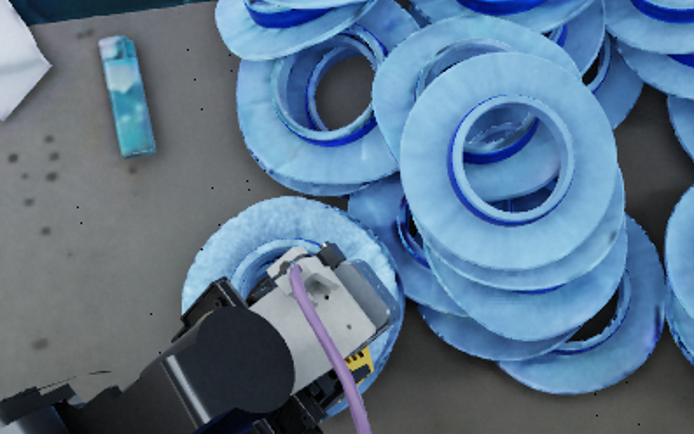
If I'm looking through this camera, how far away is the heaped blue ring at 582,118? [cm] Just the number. 97.8
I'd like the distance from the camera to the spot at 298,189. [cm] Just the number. 106.1
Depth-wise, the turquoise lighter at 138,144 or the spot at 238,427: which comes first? spot at 238,427
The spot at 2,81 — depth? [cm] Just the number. 108.0
